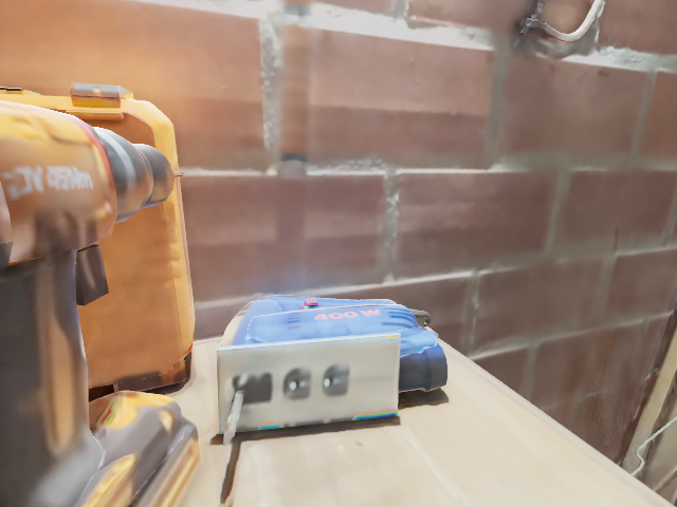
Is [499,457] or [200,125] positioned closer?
[499,457]

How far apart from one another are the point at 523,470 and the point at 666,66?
27.76 inches

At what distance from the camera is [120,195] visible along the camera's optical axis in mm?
192

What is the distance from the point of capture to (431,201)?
504 mm

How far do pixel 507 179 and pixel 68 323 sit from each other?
547 millimetres

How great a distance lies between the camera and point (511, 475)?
24.9cm

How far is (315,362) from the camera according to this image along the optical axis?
284 mm

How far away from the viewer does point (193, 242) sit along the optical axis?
40.6 cm

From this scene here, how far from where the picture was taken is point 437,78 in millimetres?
460

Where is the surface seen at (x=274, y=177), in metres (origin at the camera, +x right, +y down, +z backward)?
(-0.073, -0.087, -0.420)

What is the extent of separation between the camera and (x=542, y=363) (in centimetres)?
68.6

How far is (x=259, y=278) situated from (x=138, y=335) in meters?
0.154

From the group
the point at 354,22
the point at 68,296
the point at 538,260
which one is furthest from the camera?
the point at 538,260

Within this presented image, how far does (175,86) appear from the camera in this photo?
362 mm

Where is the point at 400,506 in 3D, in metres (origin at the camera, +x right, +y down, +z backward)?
(0.038, 0.157, -0.228)

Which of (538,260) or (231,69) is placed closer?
(231,69)

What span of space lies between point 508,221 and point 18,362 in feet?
1.897
